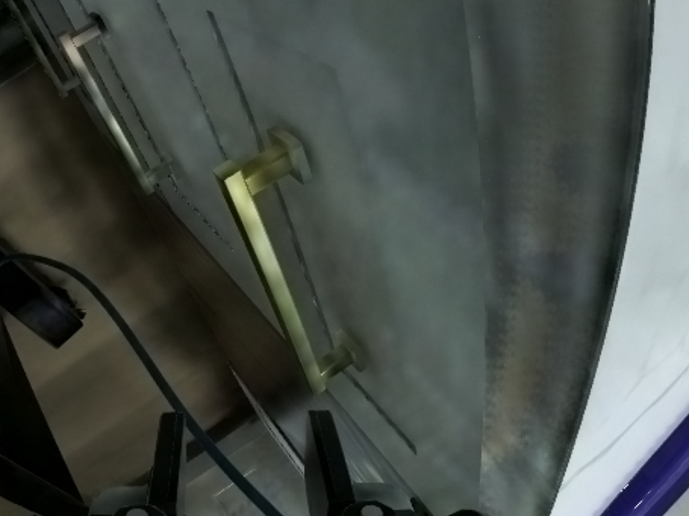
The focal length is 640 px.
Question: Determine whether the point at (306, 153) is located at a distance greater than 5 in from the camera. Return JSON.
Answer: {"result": true}

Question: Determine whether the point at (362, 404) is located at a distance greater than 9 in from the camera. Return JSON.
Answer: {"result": true}

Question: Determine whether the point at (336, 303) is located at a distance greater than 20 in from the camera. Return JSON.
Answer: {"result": false}

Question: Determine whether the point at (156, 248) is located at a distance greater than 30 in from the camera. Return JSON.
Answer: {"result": true}

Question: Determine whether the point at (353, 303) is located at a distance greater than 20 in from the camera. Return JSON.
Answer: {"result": false}

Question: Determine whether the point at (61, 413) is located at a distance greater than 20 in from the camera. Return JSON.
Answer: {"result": true}

